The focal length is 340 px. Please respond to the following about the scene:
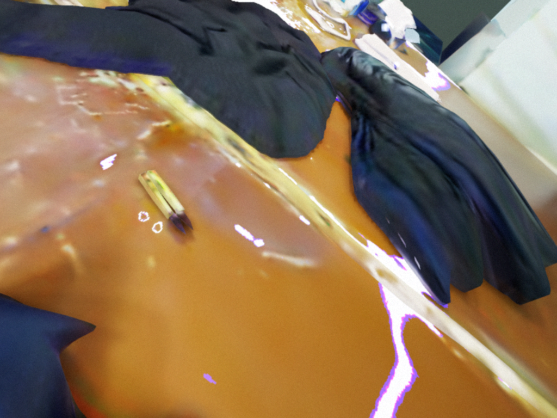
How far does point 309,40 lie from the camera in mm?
1028

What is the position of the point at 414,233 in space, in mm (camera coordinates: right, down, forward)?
(274, 49, 679)

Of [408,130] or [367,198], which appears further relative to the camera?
[408,130]

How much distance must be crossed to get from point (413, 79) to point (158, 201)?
1364mm

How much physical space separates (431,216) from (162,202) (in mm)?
535

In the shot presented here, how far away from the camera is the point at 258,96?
695mm

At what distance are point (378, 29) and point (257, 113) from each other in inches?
48.05

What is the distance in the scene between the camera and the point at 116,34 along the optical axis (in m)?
0.571

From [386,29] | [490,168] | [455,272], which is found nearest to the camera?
[455,272]

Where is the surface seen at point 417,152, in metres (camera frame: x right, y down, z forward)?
(0.315, -0.127, 0.765)

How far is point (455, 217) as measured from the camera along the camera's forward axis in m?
0.722

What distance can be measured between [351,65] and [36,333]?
98.0 centimetres

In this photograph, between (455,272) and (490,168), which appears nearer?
(455,272)

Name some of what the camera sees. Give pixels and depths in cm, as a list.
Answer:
- dark jacket [247,86]: 69.3 cm

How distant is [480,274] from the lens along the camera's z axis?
28.56 inches

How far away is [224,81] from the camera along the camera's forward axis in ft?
2.160

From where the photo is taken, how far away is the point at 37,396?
0.738 feet

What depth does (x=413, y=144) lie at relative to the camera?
2.589ft
